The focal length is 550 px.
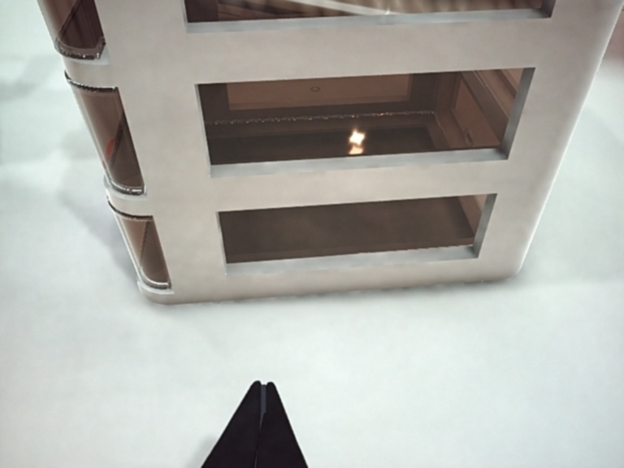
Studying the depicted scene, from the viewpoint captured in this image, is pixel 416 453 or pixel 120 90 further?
pixel 416 453

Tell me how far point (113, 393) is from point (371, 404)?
9.4cm

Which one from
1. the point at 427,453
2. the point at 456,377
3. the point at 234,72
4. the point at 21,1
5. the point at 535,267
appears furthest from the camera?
the point at 21,1

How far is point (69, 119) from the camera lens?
0.331 m

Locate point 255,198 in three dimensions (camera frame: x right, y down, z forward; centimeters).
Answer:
(-2.0, -1.2, 19.2)

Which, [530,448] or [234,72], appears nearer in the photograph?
[234,72]

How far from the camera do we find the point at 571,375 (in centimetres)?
20.4

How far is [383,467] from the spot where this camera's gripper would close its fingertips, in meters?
0.087

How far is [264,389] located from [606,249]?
0.675ft

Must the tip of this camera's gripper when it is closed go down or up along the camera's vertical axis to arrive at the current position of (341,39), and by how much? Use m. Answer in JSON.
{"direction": "up", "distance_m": 0.090}

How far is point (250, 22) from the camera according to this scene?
155 mm

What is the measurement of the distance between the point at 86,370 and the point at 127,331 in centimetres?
2.1

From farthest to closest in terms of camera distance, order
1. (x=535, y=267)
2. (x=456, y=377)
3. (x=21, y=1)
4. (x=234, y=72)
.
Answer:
1. (x=21, y=1)
2. (x=535, y=267)
3. (x=456, y=377)
4. (x=234, y=72)

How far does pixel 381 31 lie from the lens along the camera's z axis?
0.155 metres

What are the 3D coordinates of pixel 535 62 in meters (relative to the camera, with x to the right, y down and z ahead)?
(0.068, -0.052, 0.166)

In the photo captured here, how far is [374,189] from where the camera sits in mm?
195

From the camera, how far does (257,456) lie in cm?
8.8

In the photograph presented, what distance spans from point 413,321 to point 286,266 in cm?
5.6

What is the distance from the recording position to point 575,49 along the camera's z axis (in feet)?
0.540

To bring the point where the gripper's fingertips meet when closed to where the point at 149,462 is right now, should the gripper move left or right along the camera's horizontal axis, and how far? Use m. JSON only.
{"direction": "left", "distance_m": 0.044}

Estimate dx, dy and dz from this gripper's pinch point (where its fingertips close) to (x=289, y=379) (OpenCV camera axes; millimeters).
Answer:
(1, 19, 93)

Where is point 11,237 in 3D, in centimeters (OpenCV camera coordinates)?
(-14.1, 0.2, 25.7)

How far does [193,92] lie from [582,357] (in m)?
0.171

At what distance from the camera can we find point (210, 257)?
0.210 meters

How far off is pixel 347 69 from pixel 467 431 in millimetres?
127

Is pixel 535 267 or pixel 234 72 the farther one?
pixel 535 267

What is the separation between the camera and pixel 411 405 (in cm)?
19.5
